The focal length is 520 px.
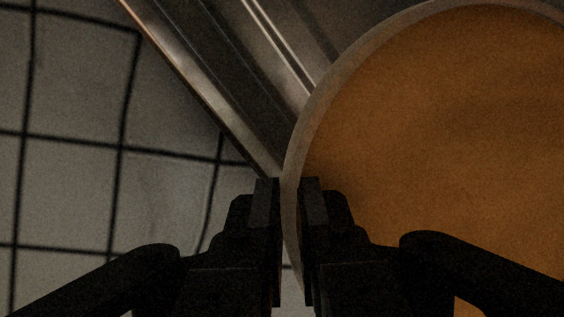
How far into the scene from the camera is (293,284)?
25.6 centimetres

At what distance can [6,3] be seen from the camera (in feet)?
0.629

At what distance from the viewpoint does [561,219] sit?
17.6 cm

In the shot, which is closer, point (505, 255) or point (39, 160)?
point (505, 255)

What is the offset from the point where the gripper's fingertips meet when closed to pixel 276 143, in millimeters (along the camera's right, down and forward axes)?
(-5, -23, 65)

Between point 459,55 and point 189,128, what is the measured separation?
0.117m

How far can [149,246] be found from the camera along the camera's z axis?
111 millimetres

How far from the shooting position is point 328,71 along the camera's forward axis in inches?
5.83

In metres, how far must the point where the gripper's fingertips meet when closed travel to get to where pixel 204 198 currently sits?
0.086

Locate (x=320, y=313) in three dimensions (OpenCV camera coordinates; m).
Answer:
(0.009, 0.035, 0.117)

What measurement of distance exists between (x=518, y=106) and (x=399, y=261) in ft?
0.251

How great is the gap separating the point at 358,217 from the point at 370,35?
5.4 centimetres

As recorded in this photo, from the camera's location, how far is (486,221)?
169 mm

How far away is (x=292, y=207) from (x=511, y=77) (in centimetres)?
7.6

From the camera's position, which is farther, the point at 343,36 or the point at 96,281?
the point at 343,36

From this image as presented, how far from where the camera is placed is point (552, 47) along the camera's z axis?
0.154m

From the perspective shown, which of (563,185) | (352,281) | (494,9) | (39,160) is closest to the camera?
(352,281)

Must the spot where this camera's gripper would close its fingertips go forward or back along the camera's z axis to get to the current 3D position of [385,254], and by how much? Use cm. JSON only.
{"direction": "back", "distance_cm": 3.9}

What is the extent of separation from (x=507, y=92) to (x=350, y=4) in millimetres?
88

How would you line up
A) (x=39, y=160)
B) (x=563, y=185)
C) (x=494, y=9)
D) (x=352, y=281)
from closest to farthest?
1. (x=352, y=281)
2. (x=494, y=9)
3. (x=563, y=185)
4. (x=39, y=160)

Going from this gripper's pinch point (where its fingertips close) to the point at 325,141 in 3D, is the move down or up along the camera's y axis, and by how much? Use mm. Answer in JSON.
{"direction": "up", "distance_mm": 22}

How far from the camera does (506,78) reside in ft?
0.506

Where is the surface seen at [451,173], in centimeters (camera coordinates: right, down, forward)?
(5.1, 0.4, 15.8)

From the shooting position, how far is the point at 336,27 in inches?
8.76

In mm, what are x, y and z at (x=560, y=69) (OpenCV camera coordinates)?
(84, -27, 157)

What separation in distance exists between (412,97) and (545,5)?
44 millimetres

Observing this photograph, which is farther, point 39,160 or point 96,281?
point 39,160
